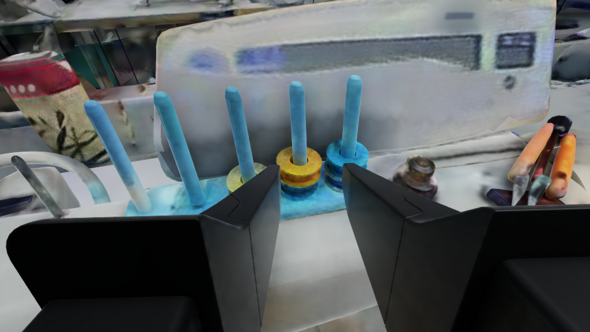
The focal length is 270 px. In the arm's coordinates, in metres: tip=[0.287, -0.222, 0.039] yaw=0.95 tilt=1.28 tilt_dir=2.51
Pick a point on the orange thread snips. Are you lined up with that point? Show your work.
Orange thread snips: pixel (562, 178)
Spot straight below the gripper: (308, 224)
Error right in the picture ≈ 0.135 m
Error up in the picture ≈ 0.016 m
Picture right, in the arm's axes = (cos(yaw), sin(yaw)) = (cos(0.95), sin(0.95)) = (0.582, 0.813)
Picture up, in the arm's axes = (-sin(yaw), cos(yaw)) = (-0.813, 0.582)
Move = error right × picture right + error up × picture up = 0.135 × (0.582, 0.813) + 0.016 × (-0.813, 0.582) = (0.066, 0.119) m
Goal = tip + move = (0.287, -0.222) + (0.066, 0.119) = (0.353, -0.103) m
Length of the move = √(0.066² + 0.119²) = 0.136 m
Lined up (within 0.02 m)? 0.136 ≥ 0.02, so no
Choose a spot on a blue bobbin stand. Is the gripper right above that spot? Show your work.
Blue bobbin stand: pixel (166, 197)
Spot straight below the gripper: (308, 224)
Error right in the picture ≈ -0.073 m
Error up in the picture ≈ 0.012 m
Picture right, in the arm's axes = (cos(yaw), sin(yaw)) = (cos(0.95), sin(0.95)) = (0.582, 0.813)
Picture up, in the arm's axes = (-sin(yaw), cos(yaw)) = (-0.813, 0.582)
Move = error right × picture right + error up × picture up = -0.073 × (0.582, 0.813) + 0.012 × (-0.813, 0.582) = (-0.052, -0.052) m
Goal = tip + move = (0.287, -0.222) + (-0.052, -0.052) = (0.235, -0.274) m
Length of the move = √((-0.052)² + (-0.052)²) = 0.074 m
Lined up (within 0.02 m)? 0.074 ≥ 0.02, so no
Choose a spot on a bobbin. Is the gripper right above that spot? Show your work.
Bobbin: pixel (336, 186)
Spot straight below the gripper: (308, 224)
Error right in the picture ≈ 0.016 m
Error up in the picture ≈ 0.017 m
Picture right, in the arm's axes = (cos(yaw), sin(yaw)) = (cos(0.95), sin(0.95)) = (0.582, 0.813)
Picture up, in the arm's axes = (-sin(yaw), cos(yaw)) = (-0.813, 0.582)
Move = error right × picture right + error up × picture up = 0.016 × (0.582, 0.813) + 0.017 × (-0.813, 0.582) = (-0.005, 0.023) m
Goal = tip + move = (0.287, -0.222) + (-0.005, 0.023) = (0.282, -0.199) m
Length of the move = √((-0.005)² + 0.023²) = 0.024 m
Lined up (within 0.02 m)? 0.024 ≥ 0.02, so no
